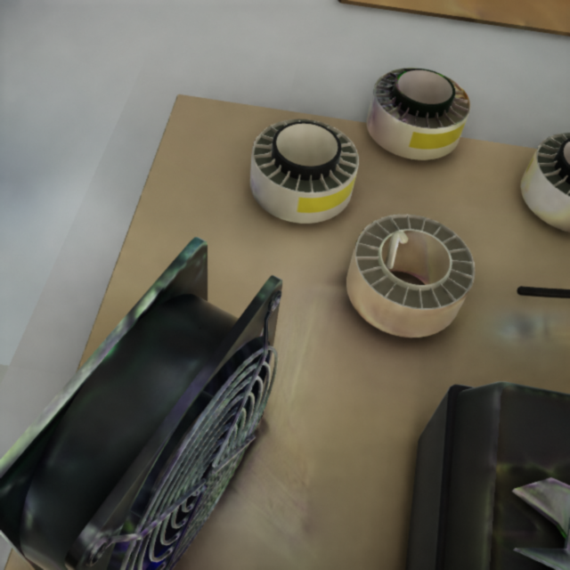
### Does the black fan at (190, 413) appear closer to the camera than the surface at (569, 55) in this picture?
Yes

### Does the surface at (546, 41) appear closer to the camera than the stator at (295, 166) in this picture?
No

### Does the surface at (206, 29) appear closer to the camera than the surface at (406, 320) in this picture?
No

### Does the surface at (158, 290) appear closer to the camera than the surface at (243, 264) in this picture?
Yes

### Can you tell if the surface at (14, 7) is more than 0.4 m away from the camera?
Yes

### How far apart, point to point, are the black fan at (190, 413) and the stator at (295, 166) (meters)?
0.196 m

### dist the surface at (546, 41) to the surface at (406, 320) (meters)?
0.352 m

